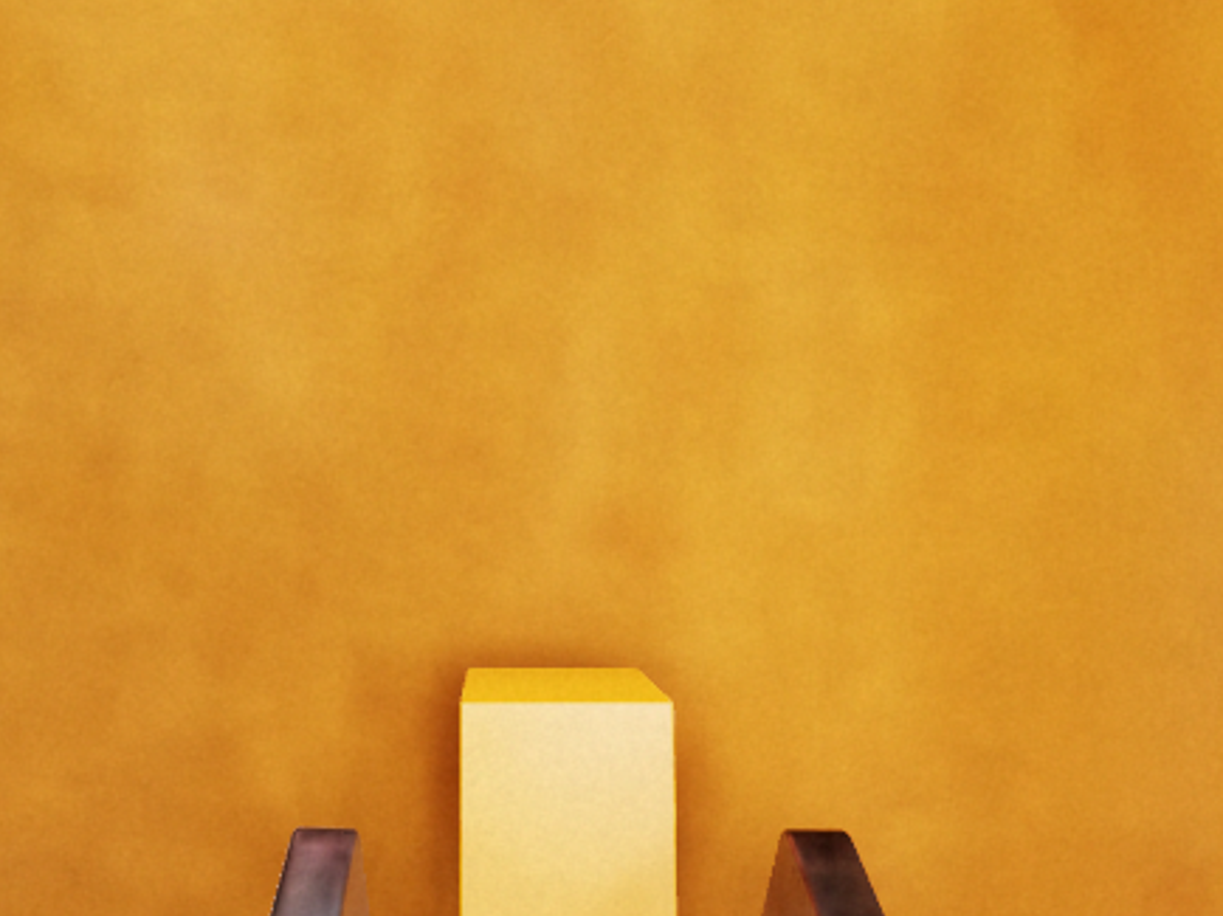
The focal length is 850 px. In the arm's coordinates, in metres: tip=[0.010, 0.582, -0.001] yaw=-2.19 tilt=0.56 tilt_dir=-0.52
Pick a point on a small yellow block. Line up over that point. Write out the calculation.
Small yellow block: at (534, 748)
Going straight down, the gripper lands at: (557, 803)
Gap right in the image ≈ -0.003 m
Gap up in the image ≈ 0.014 m
Image right, in the arm's axes = (cos(yaw), sin(yaw)) = (cos(-2.19), sin(-2.19)) = (-0.580, -0.814)
Image up, in the arm's axes = (-sin(yaw), cos(yaw)) = (0.814, -0.580)
Move = gap right · image right + gap up · image up = -0.003 · (-0.580, -0.814) + 0.014 · (0.814, -0.580) = (0.013, -0.006) m
Goal = tip + move = (0.010, 0.582) + (0.013, -0.006) = (0.023, 0.576) m
Distance to move = √(0.013² + (-0.006)²) = 0.014 m
Lined up already (within 0.02 m)? 0.014 < 0.02, so yes
